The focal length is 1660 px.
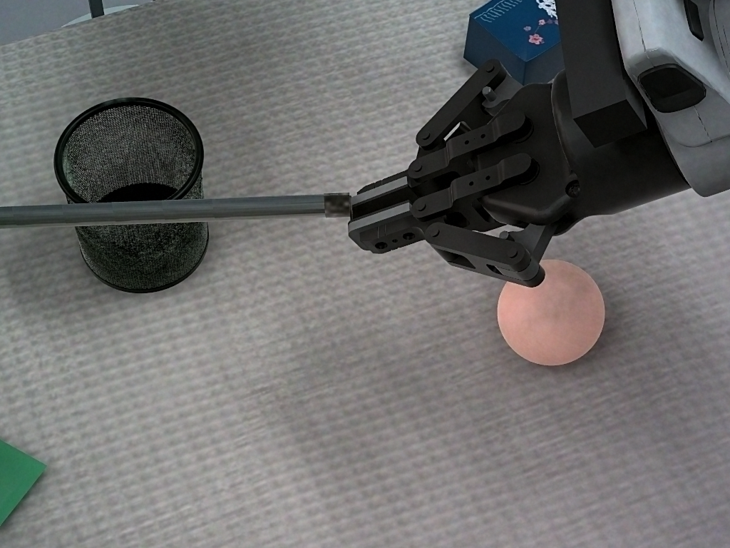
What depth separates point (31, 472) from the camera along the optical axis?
0.937 m

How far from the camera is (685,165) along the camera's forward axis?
76.1cm

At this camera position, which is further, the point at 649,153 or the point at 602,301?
the point at 602,301

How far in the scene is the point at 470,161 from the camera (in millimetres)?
839

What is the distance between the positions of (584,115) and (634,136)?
0.176 ft

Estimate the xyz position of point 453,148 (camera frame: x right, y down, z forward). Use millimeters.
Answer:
(44, -63, 830)

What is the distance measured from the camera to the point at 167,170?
1028mm

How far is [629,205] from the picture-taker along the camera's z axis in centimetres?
79.6

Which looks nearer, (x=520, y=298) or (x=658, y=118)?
(x=658, y=118)

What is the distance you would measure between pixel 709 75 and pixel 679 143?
38 millimetres

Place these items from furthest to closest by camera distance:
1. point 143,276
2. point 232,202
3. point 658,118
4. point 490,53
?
1. point 490,53
2. point 143,276
3. point 232,202
4. point 658,118

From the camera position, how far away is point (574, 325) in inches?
37.03

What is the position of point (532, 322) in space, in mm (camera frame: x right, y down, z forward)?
(95, 28, 942)

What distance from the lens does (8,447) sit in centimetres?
94.6

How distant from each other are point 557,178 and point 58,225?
0.848ft

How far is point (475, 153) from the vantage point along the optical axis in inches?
32.50
